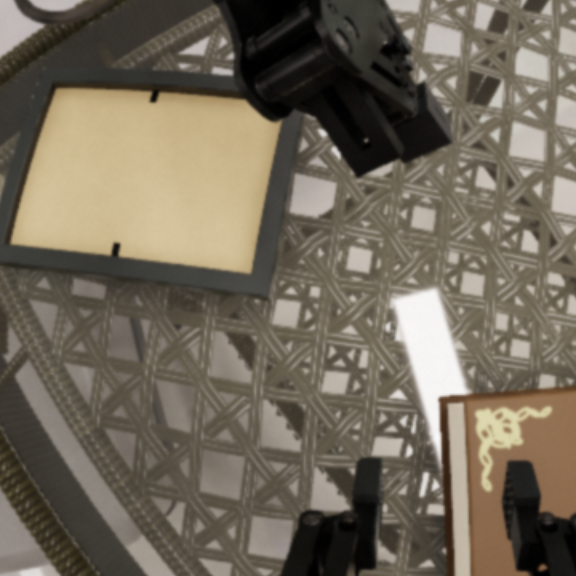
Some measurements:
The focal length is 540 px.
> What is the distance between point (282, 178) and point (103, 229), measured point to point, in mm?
93
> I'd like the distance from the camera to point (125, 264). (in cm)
25.1
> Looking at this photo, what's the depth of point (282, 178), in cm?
25.5
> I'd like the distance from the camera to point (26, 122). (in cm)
26.7
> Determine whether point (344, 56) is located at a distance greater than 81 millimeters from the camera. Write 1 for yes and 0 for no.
1
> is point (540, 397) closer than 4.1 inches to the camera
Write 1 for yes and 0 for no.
0
